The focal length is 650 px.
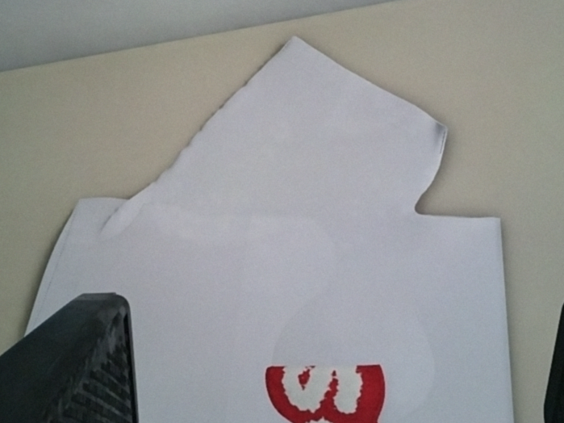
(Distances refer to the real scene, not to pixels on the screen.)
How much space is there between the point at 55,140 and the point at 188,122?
0.119 m

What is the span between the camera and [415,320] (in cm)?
40.1

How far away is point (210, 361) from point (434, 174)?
0.190 metres

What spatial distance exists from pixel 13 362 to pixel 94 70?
536mm

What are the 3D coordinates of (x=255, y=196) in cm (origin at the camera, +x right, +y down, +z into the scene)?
(-1.9, -1.1, 46.6)

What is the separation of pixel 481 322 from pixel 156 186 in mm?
248

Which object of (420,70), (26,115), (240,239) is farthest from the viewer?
(26,115)

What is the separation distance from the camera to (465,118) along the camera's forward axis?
45.6 centimetres

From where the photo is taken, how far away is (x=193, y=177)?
0.486 m

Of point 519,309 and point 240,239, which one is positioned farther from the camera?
point 240,239

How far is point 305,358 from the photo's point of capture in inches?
15.89

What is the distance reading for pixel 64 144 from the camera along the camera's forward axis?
53.5 centimetres

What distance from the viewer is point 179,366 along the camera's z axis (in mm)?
422

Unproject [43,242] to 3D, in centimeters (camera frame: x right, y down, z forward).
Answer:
(-18.3, 2.4, 49.9)

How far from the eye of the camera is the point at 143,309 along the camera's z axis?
445 mm

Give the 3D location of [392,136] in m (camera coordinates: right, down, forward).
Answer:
(0.077, -0.052, 0.454)

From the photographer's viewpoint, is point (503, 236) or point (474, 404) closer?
point (474, 404)

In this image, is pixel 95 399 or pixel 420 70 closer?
pixel 95 399

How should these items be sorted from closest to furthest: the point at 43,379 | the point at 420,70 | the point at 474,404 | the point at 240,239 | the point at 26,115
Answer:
the point at 43,379, the point at 474,404, the point at 240,239, the point at 420,70, the point at 26,115

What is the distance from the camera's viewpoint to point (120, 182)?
0.505m

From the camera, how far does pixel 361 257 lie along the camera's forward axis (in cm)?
42.5

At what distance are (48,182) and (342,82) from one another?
0.813ft

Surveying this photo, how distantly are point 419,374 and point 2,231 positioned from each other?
33.5 cm
